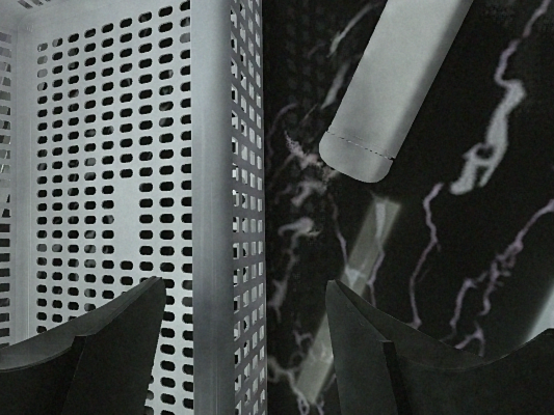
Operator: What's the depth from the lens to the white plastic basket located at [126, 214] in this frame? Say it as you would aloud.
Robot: two hundred sixty-seven millimetres
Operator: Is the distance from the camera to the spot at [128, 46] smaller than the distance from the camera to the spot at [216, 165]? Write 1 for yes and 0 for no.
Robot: 0
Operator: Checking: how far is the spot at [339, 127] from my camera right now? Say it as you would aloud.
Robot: one hundred eighty-nine millimetres
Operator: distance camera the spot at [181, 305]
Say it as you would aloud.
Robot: two hundred forty-six millimetres
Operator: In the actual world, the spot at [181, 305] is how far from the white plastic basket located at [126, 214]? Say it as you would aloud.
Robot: sixty-eight millimetres
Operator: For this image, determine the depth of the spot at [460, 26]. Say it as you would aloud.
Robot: one hundred ninety-one millimetres
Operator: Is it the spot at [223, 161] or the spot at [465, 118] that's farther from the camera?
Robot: the spot at [465, 118]
